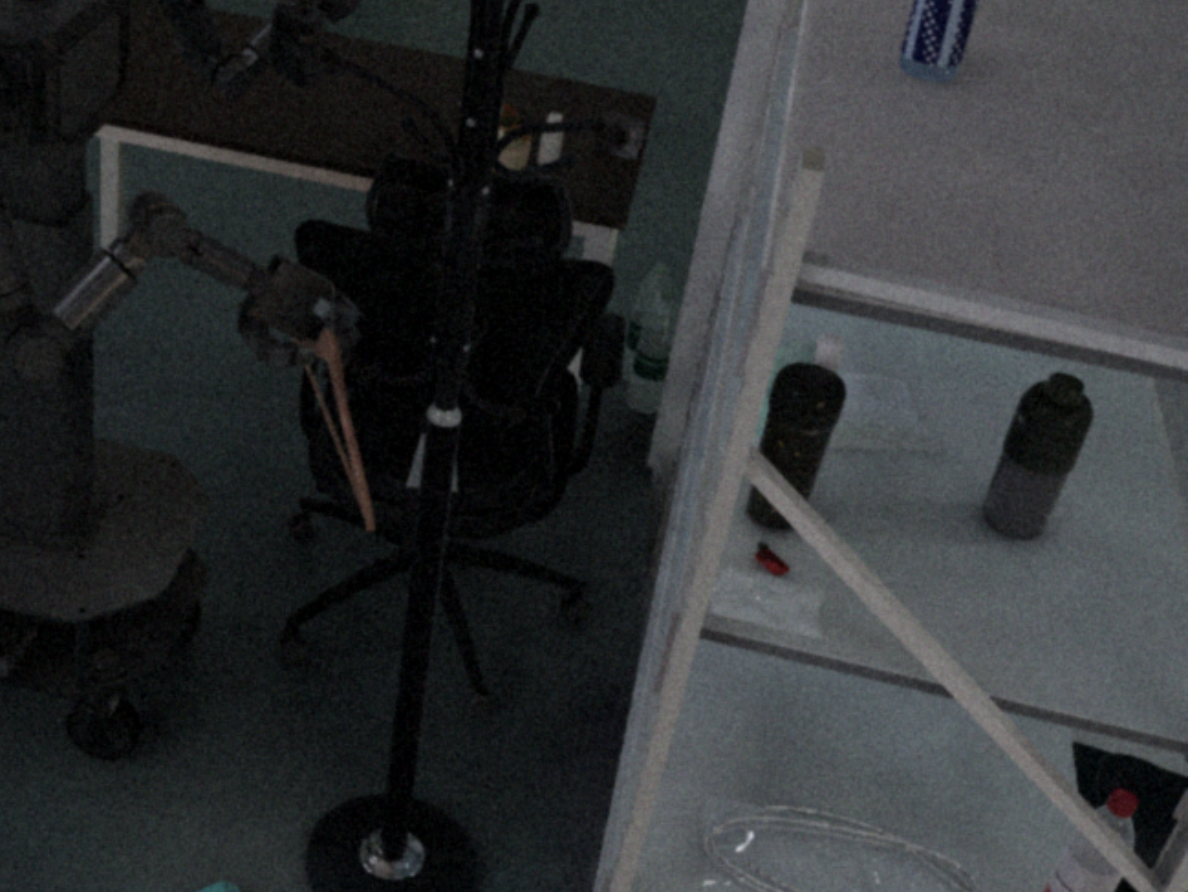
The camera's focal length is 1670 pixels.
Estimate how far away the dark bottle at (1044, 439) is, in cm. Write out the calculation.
Physical size ≈ 21.2 cm
Opposite edges: (1005, 536), (1070, 375)
Apparent size = √((1070 - 1005)² + (536 - 375)²) = 174 px
Distance from the camera = focal length × physical size / apparent size = 1670 × 21.2 / 174 = 203.5 cm
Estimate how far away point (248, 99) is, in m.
3.718
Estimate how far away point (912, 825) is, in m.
2.200
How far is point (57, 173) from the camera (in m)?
2.583
